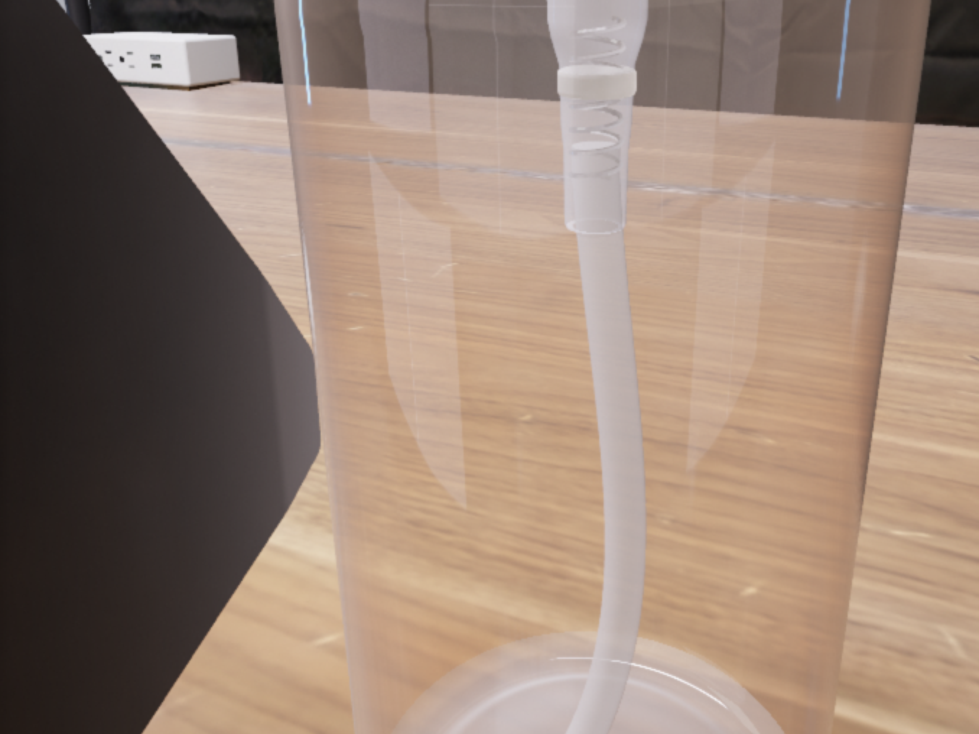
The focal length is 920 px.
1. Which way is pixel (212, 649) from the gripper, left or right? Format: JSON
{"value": "left"}
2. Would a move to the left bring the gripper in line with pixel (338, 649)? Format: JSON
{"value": true}
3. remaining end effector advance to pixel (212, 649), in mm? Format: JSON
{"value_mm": 60}
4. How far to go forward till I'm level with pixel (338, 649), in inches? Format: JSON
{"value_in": 2.4}
